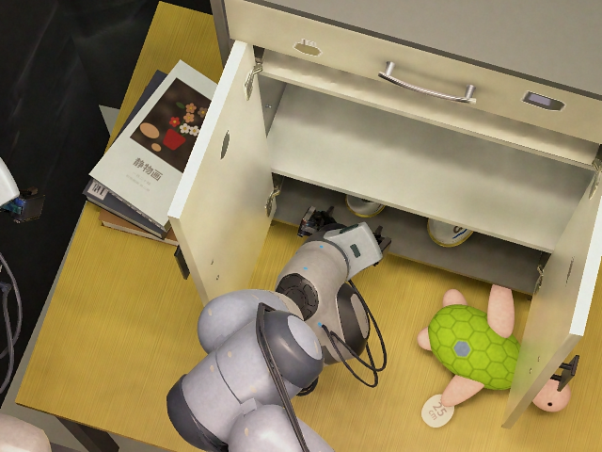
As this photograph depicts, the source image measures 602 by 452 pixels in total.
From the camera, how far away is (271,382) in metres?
1.942

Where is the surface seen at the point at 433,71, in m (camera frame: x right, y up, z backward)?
(0.153, 0.179, -1.806)

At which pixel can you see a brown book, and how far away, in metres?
(121, 225), 2.731 metres

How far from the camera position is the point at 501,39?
5.694 feet

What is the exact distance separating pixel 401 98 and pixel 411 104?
16 millimetres

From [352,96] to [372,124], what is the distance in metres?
0.460

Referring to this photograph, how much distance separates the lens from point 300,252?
2.350m

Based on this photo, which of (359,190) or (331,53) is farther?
(359,190)

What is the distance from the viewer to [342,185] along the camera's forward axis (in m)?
2.434

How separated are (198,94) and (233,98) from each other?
0.786 metres

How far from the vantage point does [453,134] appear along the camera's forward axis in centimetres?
248.2

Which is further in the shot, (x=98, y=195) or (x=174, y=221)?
(x=98, y=195)

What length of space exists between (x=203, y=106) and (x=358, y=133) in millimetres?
355

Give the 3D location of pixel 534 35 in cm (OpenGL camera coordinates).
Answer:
(26.0, 21.2, -173.6)

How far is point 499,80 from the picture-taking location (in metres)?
1.772

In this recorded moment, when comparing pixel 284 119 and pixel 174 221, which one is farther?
pixel 284 119

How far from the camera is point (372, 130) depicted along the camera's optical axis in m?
2.480

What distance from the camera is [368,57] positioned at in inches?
72.02
